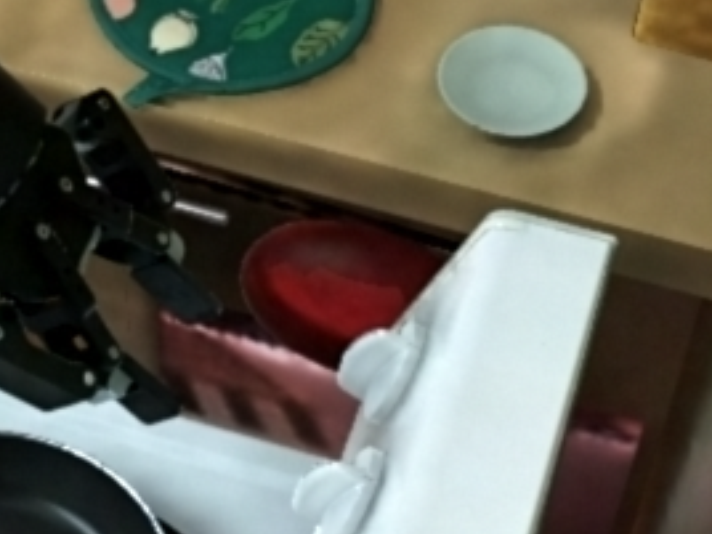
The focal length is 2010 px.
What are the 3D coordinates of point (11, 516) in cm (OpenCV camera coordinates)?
(-18.3, 13.3, 106.1)

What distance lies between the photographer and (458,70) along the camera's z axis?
1286 millimetres

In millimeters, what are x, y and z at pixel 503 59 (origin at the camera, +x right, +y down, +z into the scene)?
(95, -133, 1299)

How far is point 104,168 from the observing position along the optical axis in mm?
838

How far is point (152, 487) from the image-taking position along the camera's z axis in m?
1.093

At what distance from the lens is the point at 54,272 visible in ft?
2.540

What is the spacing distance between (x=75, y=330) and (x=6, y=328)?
53mm

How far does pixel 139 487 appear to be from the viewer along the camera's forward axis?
1.093 metres

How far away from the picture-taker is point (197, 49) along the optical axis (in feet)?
4.217

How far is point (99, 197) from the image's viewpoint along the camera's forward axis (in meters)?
0.801

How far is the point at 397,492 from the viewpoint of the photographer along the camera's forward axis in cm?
82.9

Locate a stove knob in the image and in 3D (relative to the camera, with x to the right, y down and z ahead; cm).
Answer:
(317, 492), at (-1.7, 9.8, 87.0)

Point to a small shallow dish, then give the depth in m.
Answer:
[514,96], 1.281 m

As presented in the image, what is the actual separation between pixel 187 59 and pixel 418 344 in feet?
1.417

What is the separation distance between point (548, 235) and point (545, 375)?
7.7 cm
